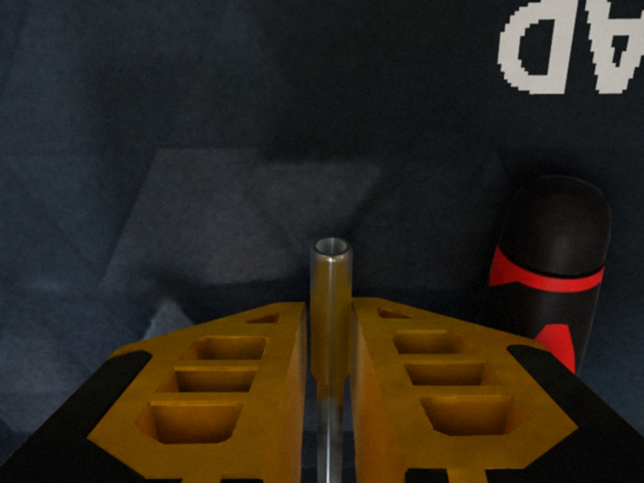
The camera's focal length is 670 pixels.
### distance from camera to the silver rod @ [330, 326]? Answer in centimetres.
Roughly 10.9 centimetres.

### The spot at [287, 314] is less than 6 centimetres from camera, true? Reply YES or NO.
NO.

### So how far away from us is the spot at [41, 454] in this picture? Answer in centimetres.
Roughly 6.5 centimetres.

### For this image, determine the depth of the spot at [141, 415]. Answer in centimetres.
Roughly 7.4 centimetres.

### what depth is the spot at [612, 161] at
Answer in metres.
Roughly 0.119 metres.

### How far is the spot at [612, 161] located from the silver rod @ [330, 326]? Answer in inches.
Roughly 2.3 inches.

